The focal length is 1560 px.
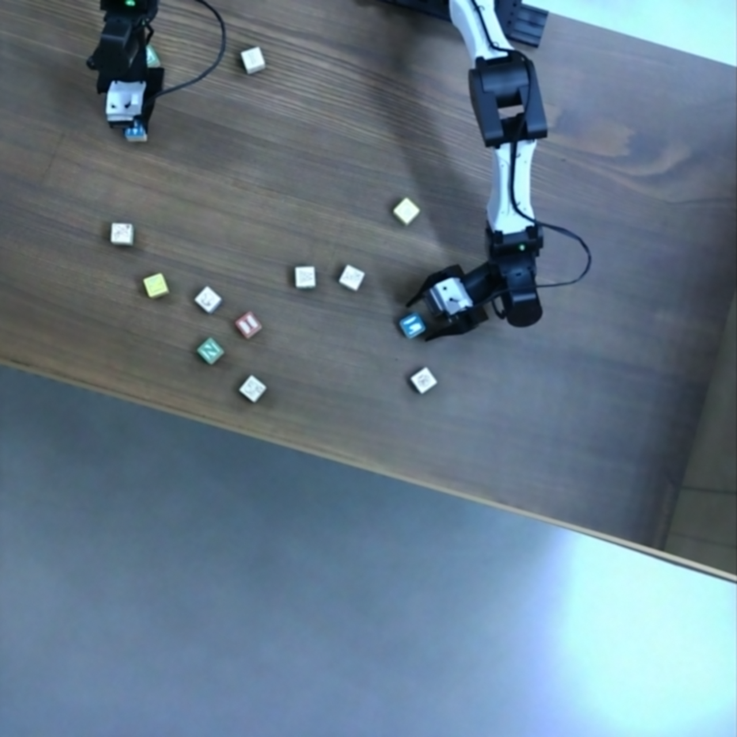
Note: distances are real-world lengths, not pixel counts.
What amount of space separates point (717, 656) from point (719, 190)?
113.6 centimetres

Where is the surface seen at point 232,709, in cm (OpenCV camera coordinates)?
(-28.0, 70.5, 322.2)

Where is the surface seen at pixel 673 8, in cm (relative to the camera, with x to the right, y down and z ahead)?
(65.6, -77.2, 335.1)

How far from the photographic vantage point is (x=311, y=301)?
254.2 centimetres

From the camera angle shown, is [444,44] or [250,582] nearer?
[444,44]

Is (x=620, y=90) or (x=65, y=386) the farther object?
(x=65, y=386)

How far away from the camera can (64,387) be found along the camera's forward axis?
128.30 inches

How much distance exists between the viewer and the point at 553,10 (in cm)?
334.3

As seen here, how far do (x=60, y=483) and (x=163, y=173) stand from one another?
0.942 meters

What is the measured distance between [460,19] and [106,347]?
768 mm

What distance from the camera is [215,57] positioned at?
256.6cm

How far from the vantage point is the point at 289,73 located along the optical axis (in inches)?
101.07

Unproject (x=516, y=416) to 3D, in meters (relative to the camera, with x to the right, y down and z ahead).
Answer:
(0.241, 0.078, 2.538)

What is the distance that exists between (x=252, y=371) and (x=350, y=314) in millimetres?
184

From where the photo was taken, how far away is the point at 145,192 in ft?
8.356

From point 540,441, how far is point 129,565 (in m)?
1.085

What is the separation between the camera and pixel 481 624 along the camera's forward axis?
3.248 m

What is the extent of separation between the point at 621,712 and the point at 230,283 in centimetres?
133.7

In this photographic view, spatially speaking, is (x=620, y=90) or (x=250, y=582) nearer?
(x=620, y=90)

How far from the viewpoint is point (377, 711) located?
3.230 meters

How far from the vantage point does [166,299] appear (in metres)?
2.536
